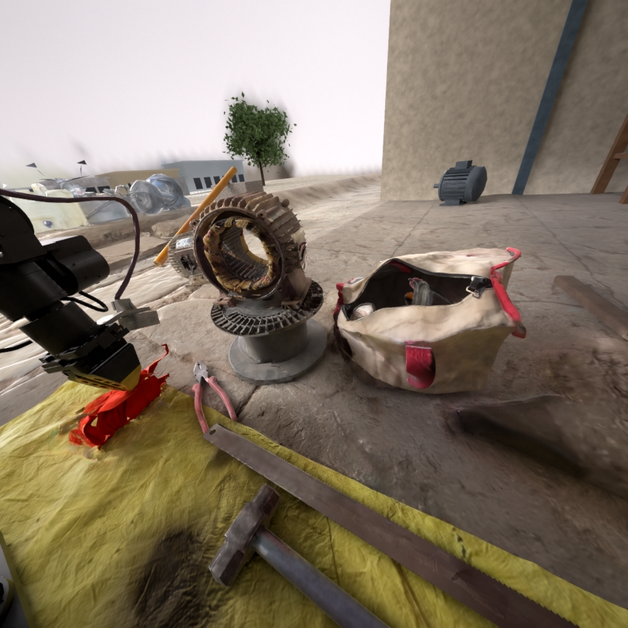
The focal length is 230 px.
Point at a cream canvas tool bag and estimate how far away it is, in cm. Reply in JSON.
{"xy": [428, 340], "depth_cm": 29.7}
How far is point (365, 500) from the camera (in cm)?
29.0
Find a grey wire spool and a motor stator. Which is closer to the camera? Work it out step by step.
Grey wire spool: pixel (298, 339), depth ≈ 51.6 cm
Motor stator: pixel (221, 247), depth ≈ 44.2 cm
Compare the depths: 44.2 < 51.6
Closer to the camera: motor stator
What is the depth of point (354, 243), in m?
1.303
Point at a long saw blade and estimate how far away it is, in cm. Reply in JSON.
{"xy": [403, 549], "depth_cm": 24.1}
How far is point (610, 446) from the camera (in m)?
0.301
